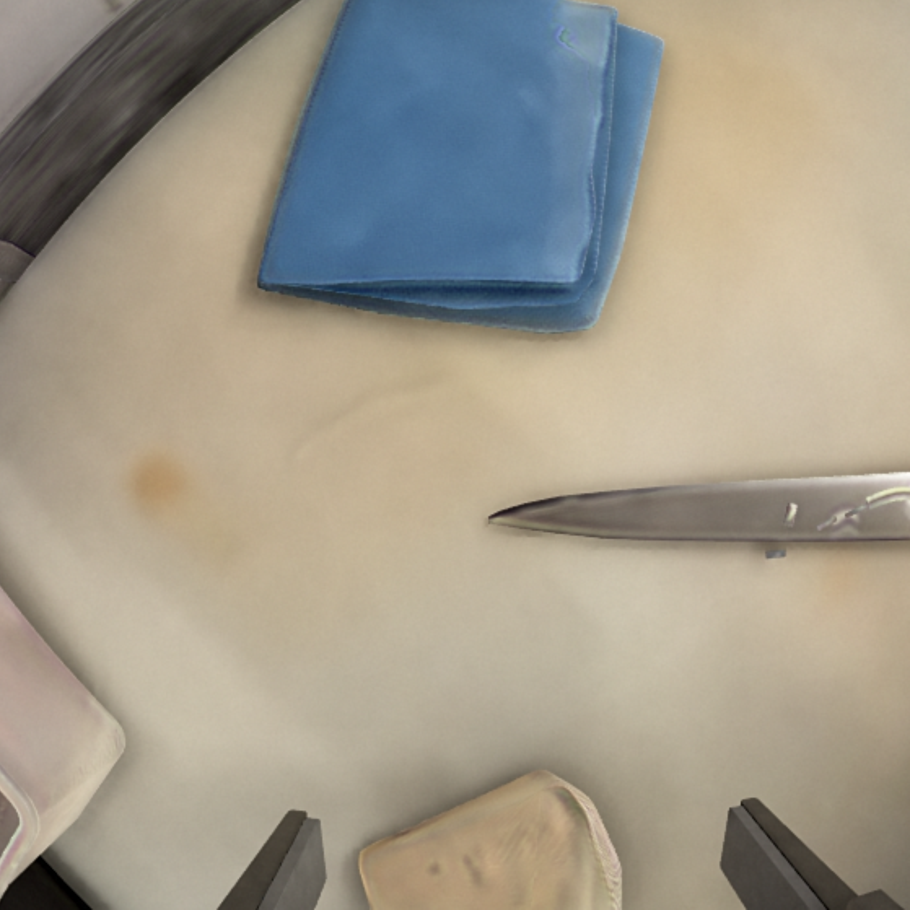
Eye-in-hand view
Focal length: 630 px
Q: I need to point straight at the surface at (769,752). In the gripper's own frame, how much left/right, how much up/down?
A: 8.9cm right and 1.4cm down
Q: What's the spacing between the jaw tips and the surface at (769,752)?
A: around 11.4cm
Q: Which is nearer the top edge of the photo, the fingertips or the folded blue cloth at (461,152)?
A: the folded blue cloth at (461,152)
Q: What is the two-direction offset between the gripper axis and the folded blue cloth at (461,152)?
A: 1.7cm left and 18.9cm up
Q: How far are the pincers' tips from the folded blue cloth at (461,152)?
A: around 20.1cm
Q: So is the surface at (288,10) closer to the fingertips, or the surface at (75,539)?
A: the surface at (75,539)
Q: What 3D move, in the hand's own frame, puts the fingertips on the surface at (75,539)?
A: 15.7cm left, 5.9cm up and 7.4cm forward
